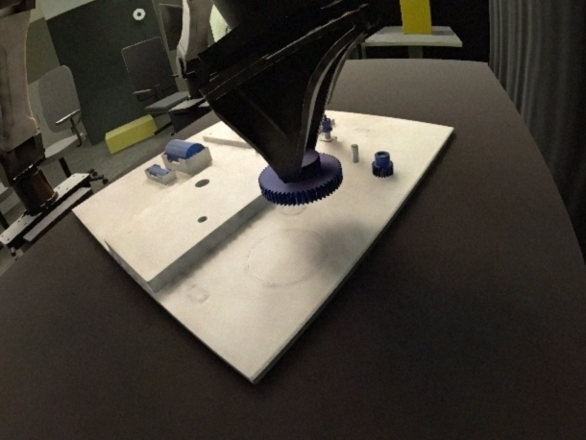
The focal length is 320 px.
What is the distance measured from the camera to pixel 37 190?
40.1 cm

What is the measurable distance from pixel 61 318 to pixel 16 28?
0.333 metres

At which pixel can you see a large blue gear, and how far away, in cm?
(312, 176), 22.2 cm

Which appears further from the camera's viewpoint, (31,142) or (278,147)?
(31,142)

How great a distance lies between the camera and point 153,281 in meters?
0.226

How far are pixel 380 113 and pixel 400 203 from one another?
10.05 inches

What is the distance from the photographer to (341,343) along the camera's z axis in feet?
0.604

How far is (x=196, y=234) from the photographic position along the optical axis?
260mm

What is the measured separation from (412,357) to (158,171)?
14.08 inches

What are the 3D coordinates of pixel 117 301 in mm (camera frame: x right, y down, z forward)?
(-150, 70, 242)

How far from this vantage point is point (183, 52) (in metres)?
0.651

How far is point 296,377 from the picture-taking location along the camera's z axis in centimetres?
17.1

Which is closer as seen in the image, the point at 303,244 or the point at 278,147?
the point at 278,147

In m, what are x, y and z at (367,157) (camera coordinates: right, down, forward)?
(0.083, -0.070, 0.348)

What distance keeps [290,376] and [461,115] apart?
0.440 metres

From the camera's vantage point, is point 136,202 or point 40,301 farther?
point 136,202

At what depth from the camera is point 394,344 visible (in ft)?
0.578

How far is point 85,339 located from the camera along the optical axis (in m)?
0.211

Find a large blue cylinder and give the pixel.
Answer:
(176,153)
